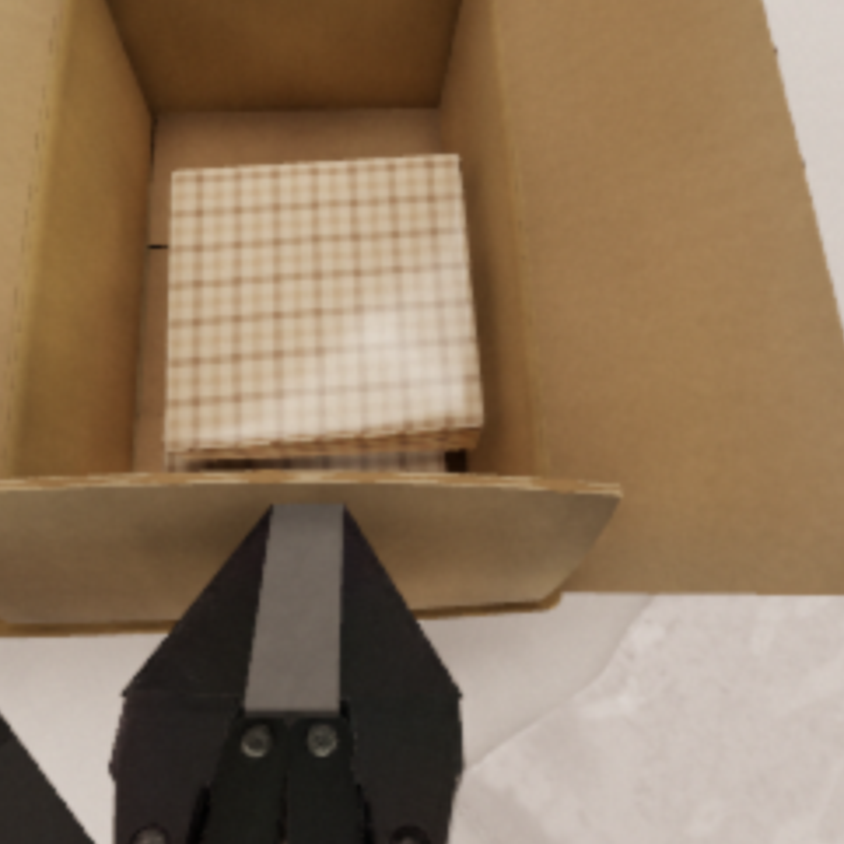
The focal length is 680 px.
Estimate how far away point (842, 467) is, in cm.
12.7
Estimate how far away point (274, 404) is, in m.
0.218
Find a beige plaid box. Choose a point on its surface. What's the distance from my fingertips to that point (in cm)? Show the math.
Where the fingertips would meet: pixel (309, 568), depth ≈ 12.3 cm
Beige plaid box: pixel (313, 295), depth ≈ 22.9 cm
Ahead = object depth - fingertip depth = 22.9 - 12.3 = 10.6 cm
Right of the fingertips ≈ -0.6 cm
Down from the fingertips ≈ -5.7 cm
Total distance = √(ahead² + right² + down²) = √(10.6² + (-0.6)² + (-5.7)²) = 12.1 cm
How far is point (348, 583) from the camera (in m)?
0.103
